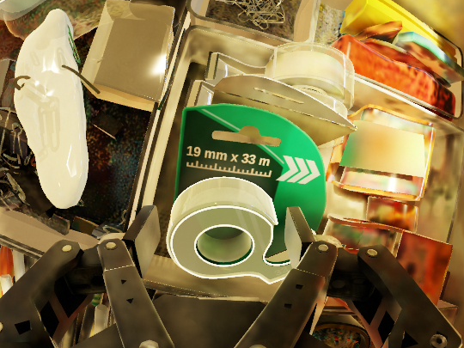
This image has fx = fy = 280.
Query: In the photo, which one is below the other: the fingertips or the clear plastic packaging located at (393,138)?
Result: The fingertips.
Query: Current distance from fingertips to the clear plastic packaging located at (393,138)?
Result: Approx. 11 centimeters.
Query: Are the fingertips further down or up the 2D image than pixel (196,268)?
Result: Up.
